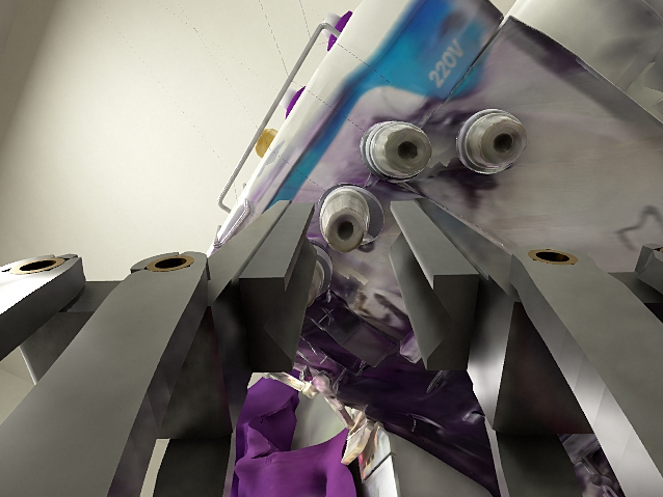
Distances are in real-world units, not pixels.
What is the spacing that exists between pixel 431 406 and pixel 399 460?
3.4 cm

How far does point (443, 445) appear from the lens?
19.7 cm

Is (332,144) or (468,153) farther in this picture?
(332,144)

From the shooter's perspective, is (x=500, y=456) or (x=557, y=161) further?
(x=557, y=161)

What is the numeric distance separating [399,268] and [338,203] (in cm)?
4.4

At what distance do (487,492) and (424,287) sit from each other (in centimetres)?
19.7

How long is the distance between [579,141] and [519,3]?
0.367 ft

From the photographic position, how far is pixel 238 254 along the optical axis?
6.8 centimetres

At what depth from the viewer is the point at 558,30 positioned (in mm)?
185

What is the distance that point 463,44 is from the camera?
5.90 inches

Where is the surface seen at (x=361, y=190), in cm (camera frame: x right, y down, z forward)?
(1.3, -2.4, 15.1)

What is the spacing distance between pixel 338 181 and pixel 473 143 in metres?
0.07

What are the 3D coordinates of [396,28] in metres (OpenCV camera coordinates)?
(0.030, -0.099, 0.163)

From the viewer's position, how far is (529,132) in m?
0.15

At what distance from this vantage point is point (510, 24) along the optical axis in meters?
0.15

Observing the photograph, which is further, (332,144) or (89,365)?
(332,144)

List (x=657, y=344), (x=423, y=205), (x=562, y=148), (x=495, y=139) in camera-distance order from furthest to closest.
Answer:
(x=562, y=148), (x=495, y=139), (x=423, y=205), (x=657, y=344)

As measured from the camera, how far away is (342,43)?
0.18 metres

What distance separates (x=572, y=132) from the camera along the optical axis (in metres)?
0.15

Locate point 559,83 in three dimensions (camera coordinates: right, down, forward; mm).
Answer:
(97, -70, 150)

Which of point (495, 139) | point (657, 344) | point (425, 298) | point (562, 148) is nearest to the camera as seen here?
point (657, 344)

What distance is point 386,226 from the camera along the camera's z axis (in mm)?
169

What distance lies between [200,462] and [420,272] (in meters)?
0.06
